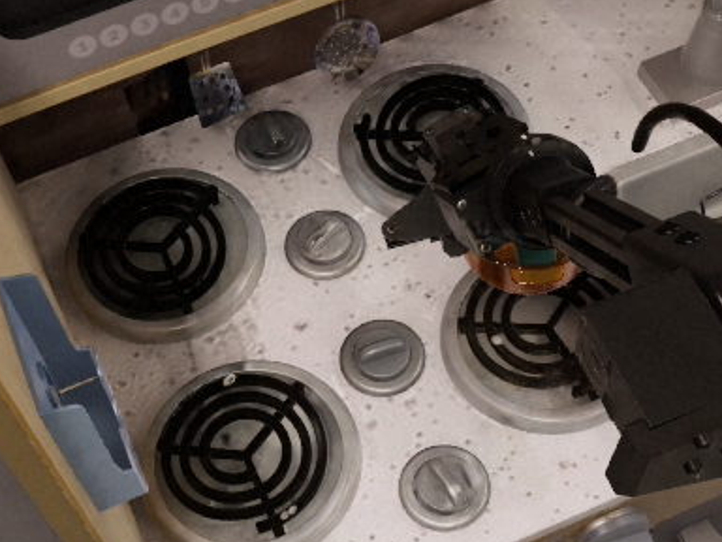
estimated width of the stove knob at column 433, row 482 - 4 cm.
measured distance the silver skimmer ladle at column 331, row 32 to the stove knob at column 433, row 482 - 30 cm.
